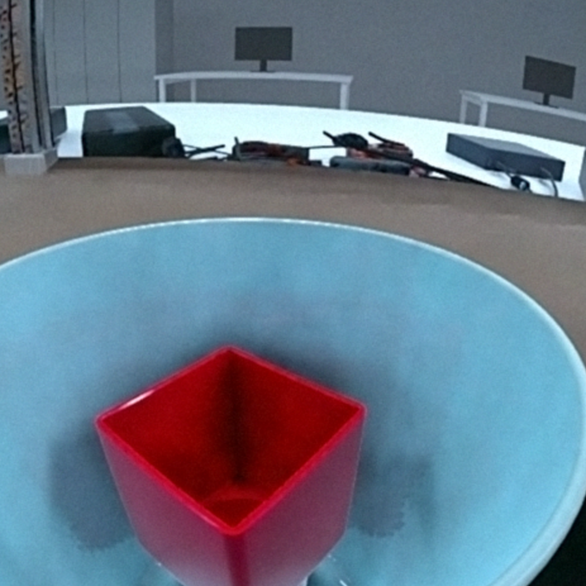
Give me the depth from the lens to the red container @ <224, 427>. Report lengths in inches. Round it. 3 inches
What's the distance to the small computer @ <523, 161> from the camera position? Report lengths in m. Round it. 0.56 metres
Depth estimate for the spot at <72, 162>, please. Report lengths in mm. 441 millimetres
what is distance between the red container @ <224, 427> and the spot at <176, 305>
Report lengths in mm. 27 millimetres
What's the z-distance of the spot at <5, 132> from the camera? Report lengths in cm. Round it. 55 centimetres
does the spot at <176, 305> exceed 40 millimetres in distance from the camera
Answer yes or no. yes
